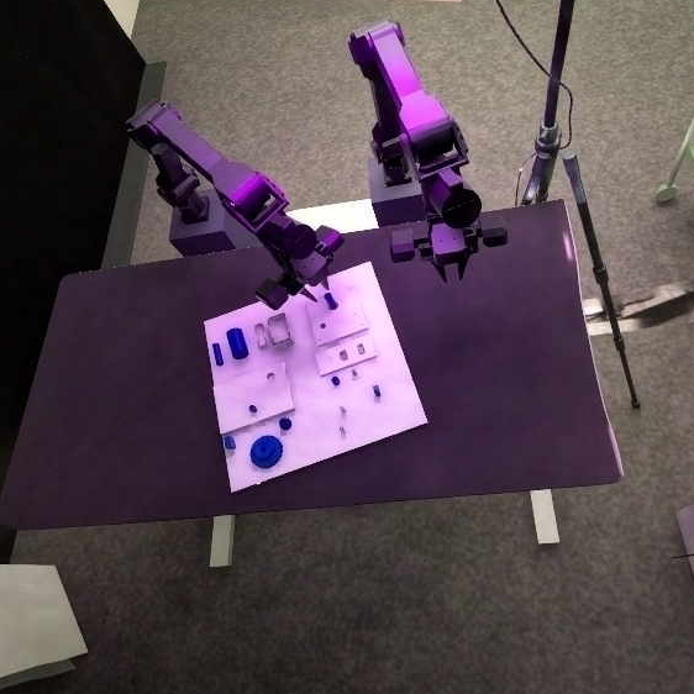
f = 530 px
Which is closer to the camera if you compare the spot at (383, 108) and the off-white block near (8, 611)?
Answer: spot at (383, 108)
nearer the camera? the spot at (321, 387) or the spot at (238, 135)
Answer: spot at (321, 387)
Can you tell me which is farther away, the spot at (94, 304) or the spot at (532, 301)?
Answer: spot at (94, 304)
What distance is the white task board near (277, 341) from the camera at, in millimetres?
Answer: 1111
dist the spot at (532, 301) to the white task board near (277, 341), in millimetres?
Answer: 520
